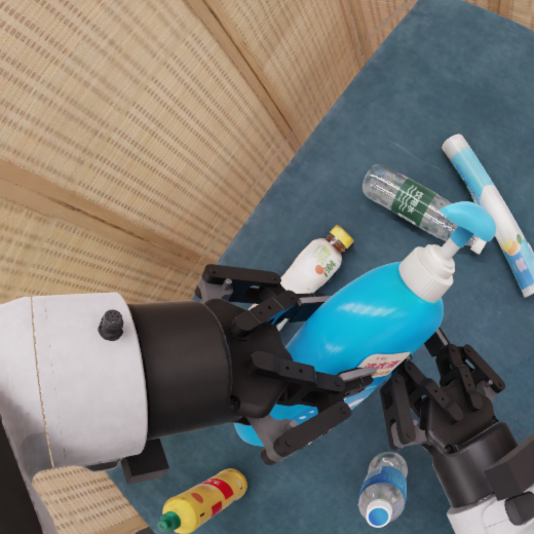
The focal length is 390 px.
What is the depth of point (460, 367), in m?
0.304
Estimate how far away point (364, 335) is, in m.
0.241
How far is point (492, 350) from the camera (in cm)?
53.1
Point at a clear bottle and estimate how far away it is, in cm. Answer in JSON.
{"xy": [376, 184], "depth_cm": 58.7}
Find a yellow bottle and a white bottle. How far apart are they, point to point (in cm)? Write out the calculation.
Yellow bottle: pixel (218, 489), depth ≈ 57.7 cm
White bottle: pixel (312, 275), depth ≈ 61.3 cm
Gap in the image plane ≈ 38.2 cm
Depth gap = 61.3 - 57.7 = 3.6 cm
Total distance = √(gap in the image plane² + depth gap²) = √(38.2² + 3.6²) = 38.4 cm
